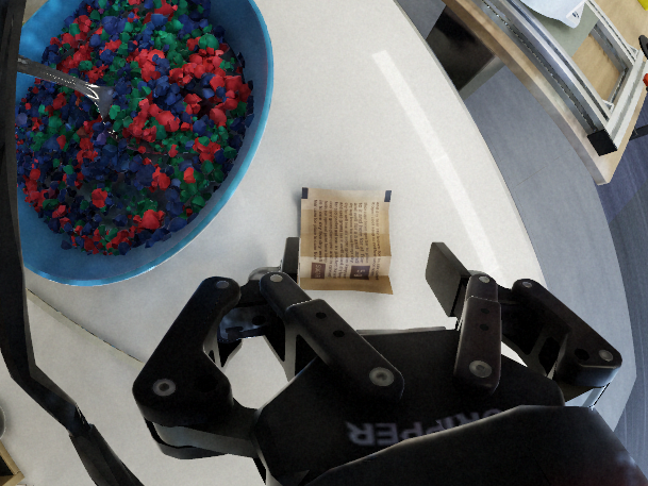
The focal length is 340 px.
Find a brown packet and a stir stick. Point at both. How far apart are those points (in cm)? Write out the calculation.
Brown packet: at (333, 234), depth ≈ 18.4 cm
Stir stick: at (86, 336), depth ≈ 16.4 cm
Difference in the image plane ≈ 17.1 cm
Depth difference = 18.4 − 16.4 = 2.0 cm
Straight-line distance = √(difference in the image plane² + depth difference²) = √(17.1² + 2.0²) = 17.2 cm
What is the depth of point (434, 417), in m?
0.06
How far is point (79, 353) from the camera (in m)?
0.16
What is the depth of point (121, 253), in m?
0.14
